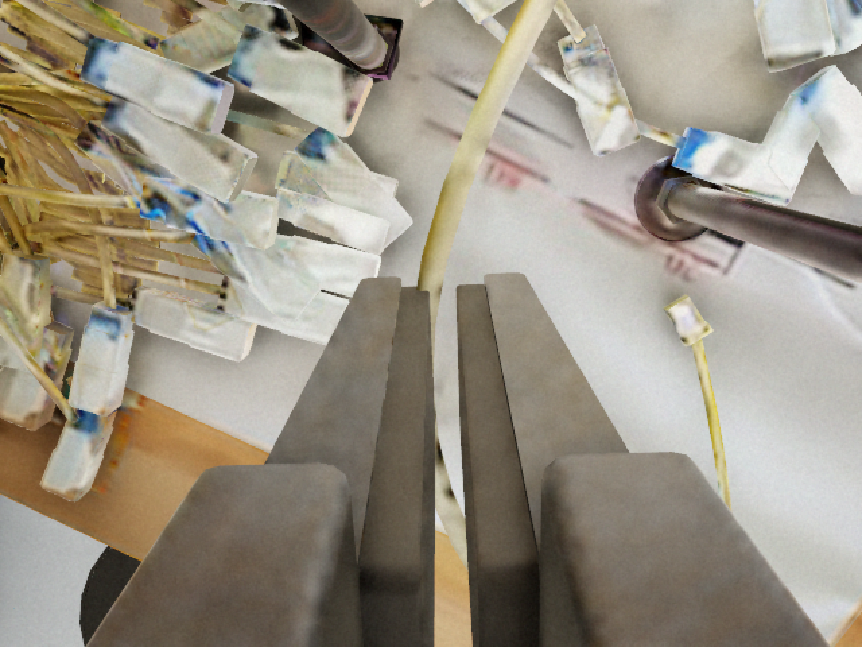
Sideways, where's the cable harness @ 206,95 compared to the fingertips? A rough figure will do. Probably 5 centimeters to the left.
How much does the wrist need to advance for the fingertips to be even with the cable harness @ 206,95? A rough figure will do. About 8 centimeters.
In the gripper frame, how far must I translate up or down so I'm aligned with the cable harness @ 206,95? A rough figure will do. 2 centimeters up in the wrist view.
